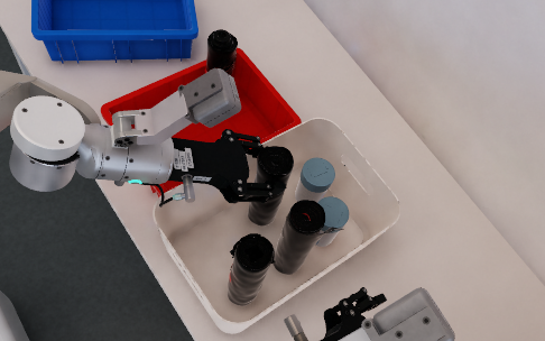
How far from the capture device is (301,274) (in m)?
0.734

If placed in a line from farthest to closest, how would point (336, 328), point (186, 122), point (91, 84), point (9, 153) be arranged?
point (9, 153) → point (91, 84) → point (186, 122) → point (336, 328)

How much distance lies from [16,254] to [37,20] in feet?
2.792

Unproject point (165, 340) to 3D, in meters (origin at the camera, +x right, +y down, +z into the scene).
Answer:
(-0.289, 0.461, 1.369)

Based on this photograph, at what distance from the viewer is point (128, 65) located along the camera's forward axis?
2.885 ft

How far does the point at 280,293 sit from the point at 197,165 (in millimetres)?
246

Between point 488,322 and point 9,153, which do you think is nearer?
point 488,322

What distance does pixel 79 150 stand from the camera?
508 mm

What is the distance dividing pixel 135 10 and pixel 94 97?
19.5cm

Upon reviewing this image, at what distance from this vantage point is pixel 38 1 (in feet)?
2.706

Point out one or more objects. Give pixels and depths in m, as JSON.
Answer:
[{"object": "blue box", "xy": [154, 2], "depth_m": 0.951}]

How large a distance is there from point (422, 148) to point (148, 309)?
0.905m

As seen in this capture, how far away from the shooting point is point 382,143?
87.7 centimetres

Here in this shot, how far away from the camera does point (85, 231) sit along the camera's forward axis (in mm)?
1492

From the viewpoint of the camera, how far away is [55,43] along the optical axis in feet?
2.671

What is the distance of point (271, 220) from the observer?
2.444 ft

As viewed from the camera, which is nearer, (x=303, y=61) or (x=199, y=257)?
(x=199, y=257)

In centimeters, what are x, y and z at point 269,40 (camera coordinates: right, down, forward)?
(-0.3, -23.8, 95.4)
